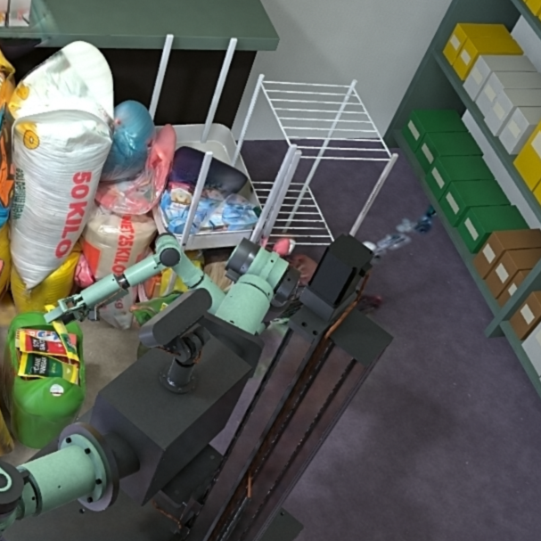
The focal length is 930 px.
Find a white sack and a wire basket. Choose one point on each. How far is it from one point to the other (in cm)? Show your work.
White sack: at (47, 150), depth ≈ 230.0 cm
Wire basket: at (0, 270), depth ≈ 216.3 cm
Offset across the image ≈ 32.4 cm
Depth offset = 230.0 - 216.3 = 13.7 cm
Straight-line distance = sqrt(offset across the image^2 + depth offset^2) = sqrt(32.4^2 + 13.7^2) = 35.2 cm
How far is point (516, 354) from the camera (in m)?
3.119
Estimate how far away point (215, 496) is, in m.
1.751
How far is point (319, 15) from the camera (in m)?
3.197
